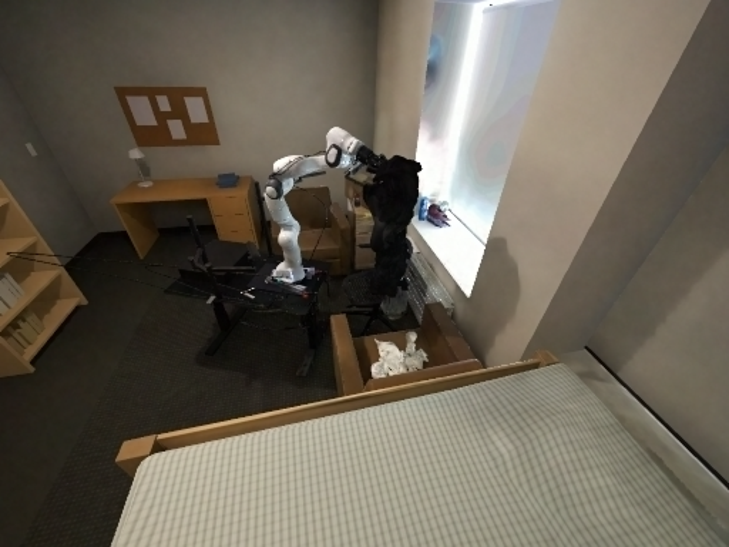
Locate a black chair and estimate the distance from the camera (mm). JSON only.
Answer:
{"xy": [375, 298], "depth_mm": 2425}

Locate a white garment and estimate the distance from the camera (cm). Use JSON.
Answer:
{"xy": [389, 349], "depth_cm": 193.4}

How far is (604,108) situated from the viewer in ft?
3.282

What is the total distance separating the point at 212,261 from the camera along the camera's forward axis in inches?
84.95

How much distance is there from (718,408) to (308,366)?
2151 millimetres

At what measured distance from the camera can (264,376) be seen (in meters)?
2.325

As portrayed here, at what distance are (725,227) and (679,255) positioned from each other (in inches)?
6.28

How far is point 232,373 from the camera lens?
92.09 inches

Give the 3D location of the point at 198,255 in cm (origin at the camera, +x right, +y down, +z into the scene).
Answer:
(-91.4, -9.8, 162.5)

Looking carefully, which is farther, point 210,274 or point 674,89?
point 210,274

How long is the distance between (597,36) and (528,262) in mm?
861

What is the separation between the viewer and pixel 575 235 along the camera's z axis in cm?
115.7

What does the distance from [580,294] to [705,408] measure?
1.844 feet

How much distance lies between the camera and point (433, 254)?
8.138ft

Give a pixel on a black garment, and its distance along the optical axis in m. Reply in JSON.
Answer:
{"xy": [393, 224], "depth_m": 1.493}

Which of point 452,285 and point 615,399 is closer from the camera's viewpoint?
point 615,399

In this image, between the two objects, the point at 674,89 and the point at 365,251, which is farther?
the point at 365,251

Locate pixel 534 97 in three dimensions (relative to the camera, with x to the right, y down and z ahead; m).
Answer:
(0.739, -0.764, 1.280)

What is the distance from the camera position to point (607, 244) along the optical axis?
117.1cm

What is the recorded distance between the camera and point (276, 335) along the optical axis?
266.8cm
